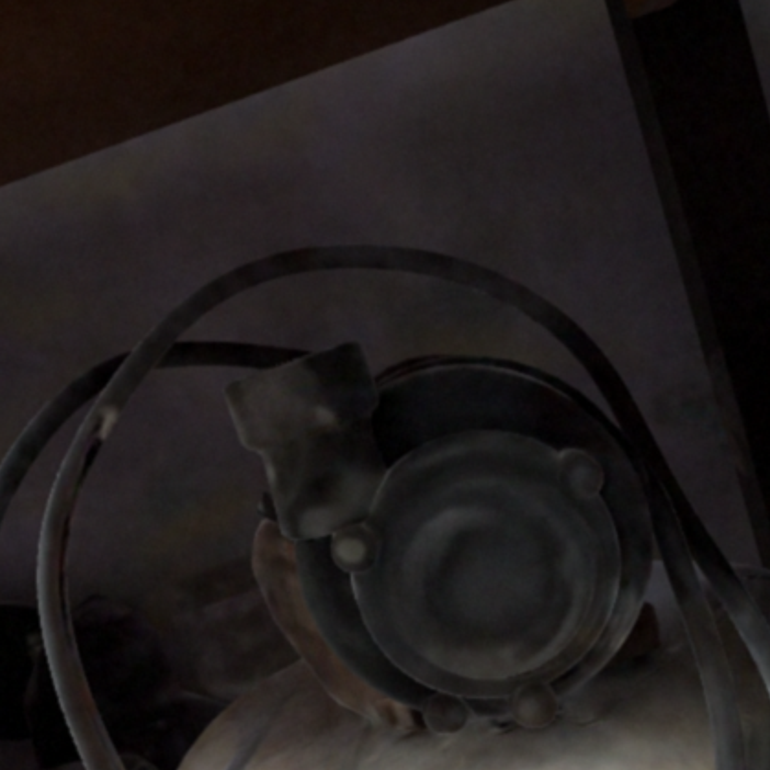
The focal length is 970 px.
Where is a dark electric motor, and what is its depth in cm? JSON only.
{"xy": [458, 579], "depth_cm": 33.4}
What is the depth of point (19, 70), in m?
0.479
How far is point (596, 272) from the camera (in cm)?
66.4
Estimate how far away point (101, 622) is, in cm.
66.3
